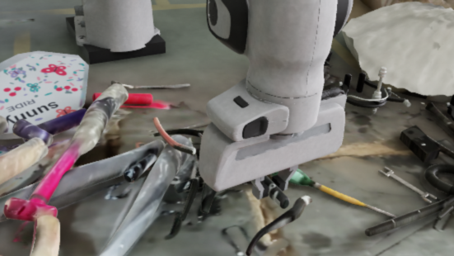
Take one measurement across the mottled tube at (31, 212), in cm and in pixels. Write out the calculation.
Real span ≈ 7.2 cm
Edge pixels: (5, 202), (60, 225)
Apparent span = √((60 - 5)² + (225 - 202)²) = 60 px
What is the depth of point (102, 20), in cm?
106.0
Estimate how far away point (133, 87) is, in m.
1.008
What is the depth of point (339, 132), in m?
0.665
